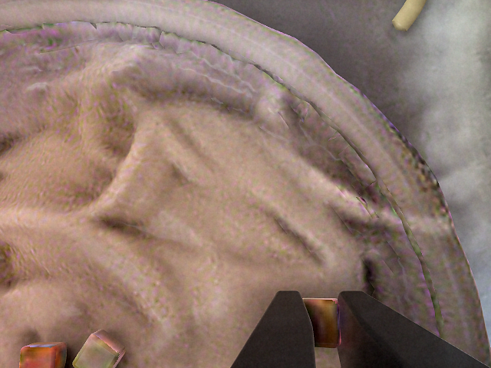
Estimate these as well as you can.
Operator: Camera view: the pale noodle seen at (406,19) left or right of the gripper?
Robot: Right, judging by the image.
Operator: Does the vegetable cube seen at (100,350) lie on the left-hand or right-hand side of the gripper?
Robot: I'm going with left.
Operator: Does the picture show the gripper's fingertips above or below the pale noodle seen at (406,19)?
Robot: In the picture, the gripper's fingertips are below the pale noodle seen at (406,19).
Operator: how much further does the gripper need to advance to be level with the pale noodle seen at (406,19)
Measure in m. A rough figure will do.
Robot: Approximately 0.10m.
